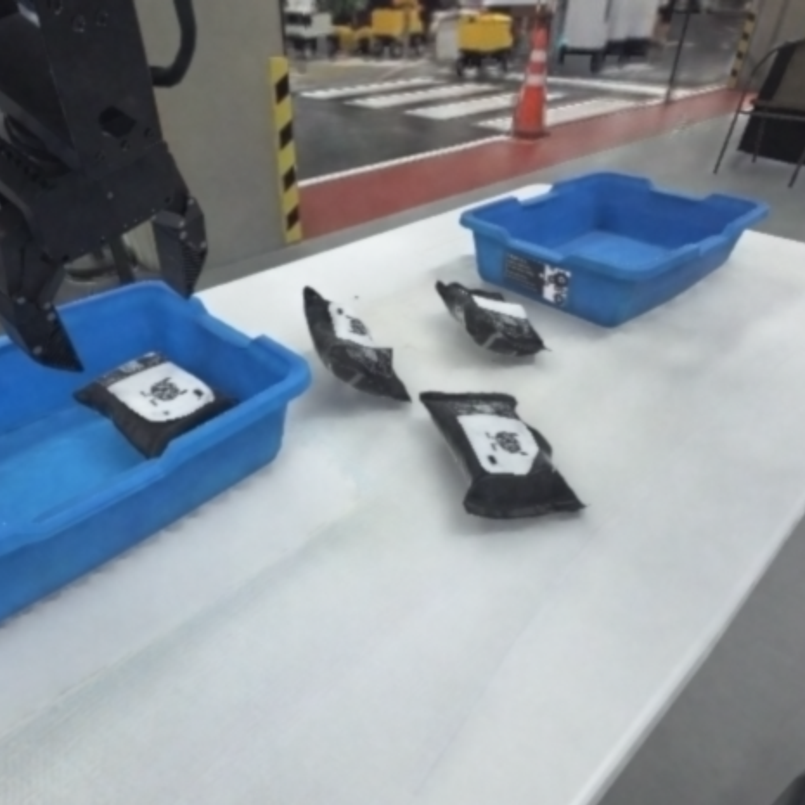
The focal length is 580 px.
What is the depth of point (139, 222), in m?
0.322
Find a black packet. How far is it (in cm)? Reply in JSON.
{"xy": [333, 322], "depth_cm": 51.7}
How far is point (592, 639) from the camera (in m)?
0.319
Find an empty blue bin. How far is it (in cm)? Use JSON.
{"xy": [611, 257], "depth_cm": 76.2}
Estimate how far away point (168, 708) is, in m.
0.290
